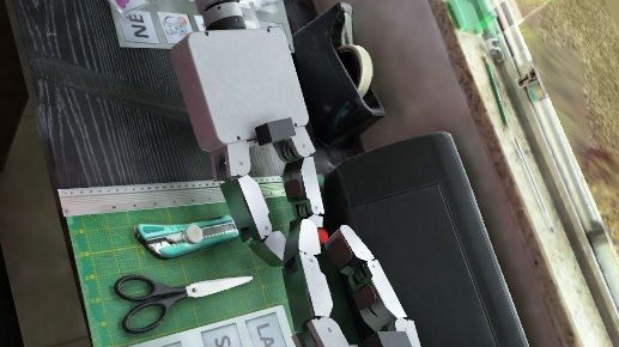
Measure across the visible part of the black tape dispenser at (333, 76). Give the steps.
True span ≈ 20.3 cm
Endpoints: (315, 19), (354, 142)
Apparent span = √((354 - 315)² + (142 - 19)²) = 129 px
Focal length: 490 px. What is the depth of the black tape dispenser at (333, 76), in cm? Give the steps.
Depth = focal length × true span / apparent span = 490 × 20.3 / 129 = 77.1 cm
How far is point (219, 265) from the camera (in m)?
0.602
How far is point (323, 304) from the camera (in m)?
0.485
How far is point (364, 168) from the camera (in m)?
0.656
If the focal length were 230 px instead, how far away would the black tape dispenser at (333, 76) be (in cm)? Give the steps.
Depth = focal length × true span / apparent span = 230 × 20.3 / 129 = 36.2 cm
